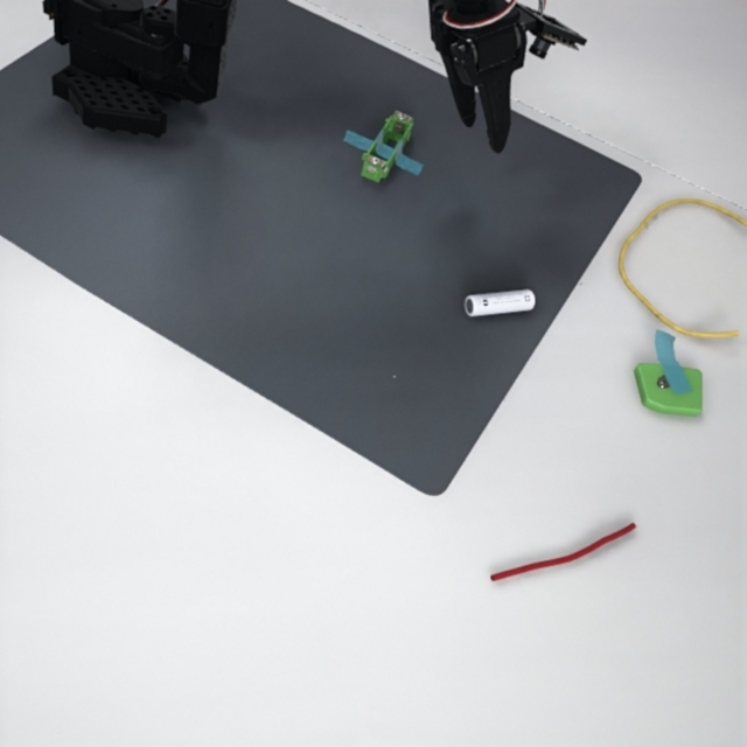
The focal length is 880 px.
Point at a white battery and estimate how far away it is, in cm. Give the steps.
Position in the image: (516, 304)
Edge pixels: (464, 306), (534, 298)
Span in the image = √((534 − 464)² + (306 − 298)²) = 70 px
True span ≈ 5.1 cm
Depth = focal length × true span ÷ span in the image = 880 × 5.1 ÷ 70 = 64.1 cm
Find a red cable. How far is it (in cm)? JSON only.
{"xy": [608, 538], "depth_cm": 51.8}
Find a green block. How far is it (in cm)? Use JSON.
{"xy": [669, 382], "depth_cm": 60.9}
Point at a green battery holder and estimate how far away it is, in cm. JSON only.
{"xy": [399, 130], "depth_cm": 72.8}
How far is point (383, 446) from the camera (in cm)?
52.9
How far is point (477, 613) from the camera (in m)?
0.475
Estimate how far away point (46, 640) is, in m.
0.416
